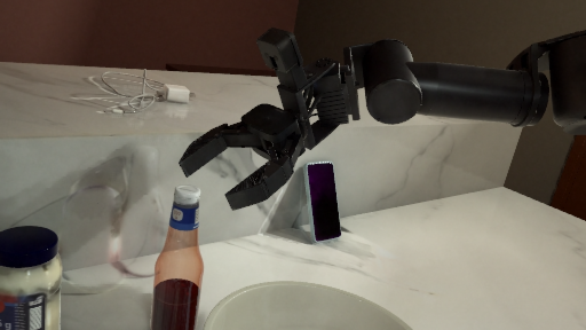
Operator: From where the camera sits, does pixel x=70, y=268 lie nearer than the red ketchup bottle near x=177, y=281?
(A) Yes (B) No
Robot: B
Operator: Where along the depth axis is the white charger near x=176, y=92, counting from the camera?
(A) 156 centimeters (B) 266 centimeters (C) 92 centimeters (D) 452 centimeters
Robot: C
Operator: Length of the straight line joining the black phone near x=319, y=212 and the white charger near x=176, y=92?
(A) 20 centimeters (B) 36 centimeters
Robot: B
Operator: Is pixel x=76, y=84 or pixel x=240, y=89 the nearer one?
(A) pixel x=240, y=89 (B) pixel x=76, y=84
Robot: B
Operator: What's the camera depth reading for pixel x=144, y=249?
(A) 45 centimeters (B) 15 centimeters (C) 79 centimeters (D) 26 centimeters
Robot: C
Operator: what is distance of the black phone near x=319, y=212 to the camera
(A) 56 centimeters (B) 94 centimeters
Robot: B
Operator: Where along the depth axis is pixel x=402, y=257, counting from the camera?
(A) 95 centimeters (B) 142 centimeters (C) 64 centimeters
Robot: A
